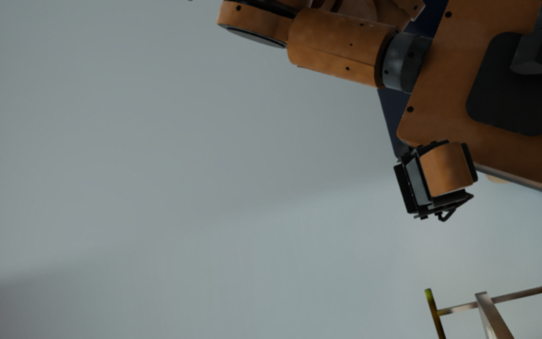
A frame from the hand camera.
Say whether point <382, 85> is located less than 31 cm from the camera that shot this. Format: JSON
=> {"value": false}
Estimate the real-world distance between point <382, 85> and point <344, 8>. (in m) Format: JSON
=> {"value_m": 0.143}
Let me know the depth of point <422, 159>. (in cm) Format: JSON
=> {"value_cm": 34.9}
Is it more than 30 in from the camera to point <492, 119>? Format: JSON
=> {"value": false}
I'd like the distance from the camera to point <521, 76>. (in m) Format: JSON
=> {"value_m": 0.428}
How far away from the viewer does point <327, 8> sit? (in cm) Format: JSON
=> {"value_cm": 59.3}
